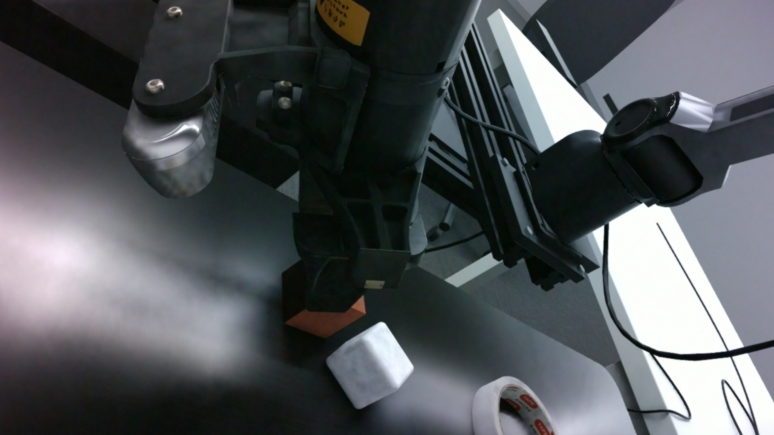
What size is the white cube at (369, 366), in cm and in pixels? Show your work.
Actual size ≈ 4.1 cm
Opposite edges: (340, 386), (400, 347)
Size in the image = √((400 − 340)² + (386 − 347)²) = 72 px
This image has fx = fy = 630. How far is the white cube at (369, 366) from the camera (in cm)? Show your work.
Distance = focal length × actual size / size in the image = 630 × 4.1 / 72 = 35.9 cm
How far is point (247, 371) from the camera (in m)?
0.315
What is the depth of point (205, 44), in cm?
21.7
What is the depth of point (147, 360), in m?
0.276
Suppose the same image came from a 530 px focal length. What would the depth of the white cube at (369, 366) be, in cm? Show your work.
Distance = focal length × actual size / size in the image = 530 × 4.1 / 72 = 30.2 cm
